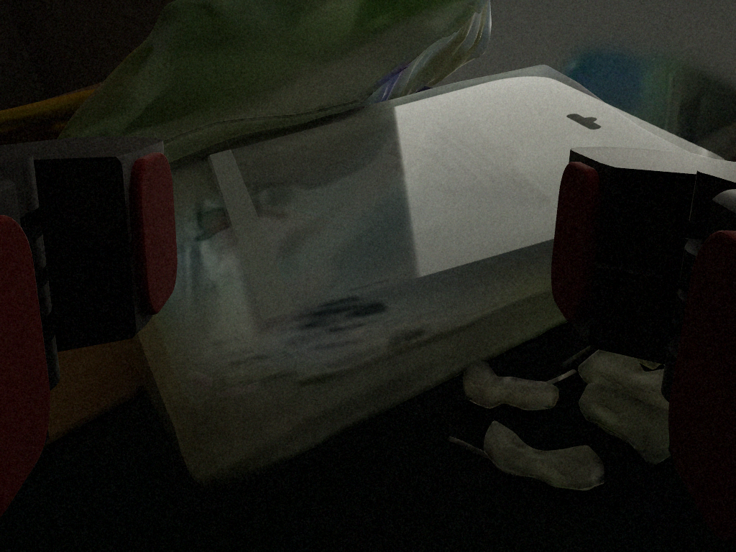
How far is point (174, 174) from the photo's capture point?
35.7cm

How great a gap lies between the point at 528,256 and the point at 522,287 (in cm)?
1.1

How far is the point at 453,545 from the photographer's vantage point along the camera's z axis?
0.584 feet

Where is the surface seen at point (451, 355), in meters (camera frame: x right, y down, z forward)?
(0.028, 0.027, 0.219)

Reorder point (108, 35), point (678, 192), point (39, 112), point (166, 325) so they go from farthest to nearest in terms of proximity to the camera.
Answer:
point (108, 35) → point (39, 112) → point (166, 325) → point (678, 192)

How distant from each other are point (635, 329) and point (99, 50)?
5.412 ft

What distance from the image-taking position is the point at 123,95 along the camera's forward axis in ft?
1.259

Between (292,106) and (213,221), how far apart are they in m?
0.116

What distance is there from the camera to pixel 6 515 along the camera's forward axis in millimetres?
216

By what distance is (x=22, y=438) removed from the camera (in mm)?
83

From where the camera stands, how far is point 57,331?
128 millimetres

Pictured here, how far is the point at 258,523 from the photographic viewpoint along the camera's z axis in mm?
195

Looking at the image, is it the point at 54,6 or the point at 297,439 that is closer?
the point at 297,439

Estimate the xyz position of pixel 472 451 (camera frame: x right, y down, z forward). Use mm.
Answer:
(33, 55, 204)

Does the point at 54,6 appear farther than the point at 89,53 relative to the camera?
Yes

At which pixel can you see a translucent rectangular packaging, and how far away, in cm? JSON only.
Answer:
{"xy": [427, 175], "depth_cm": 28.4}

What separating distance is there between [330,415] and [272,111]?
217 millimetres

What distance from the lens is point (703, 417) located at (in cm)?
8.1
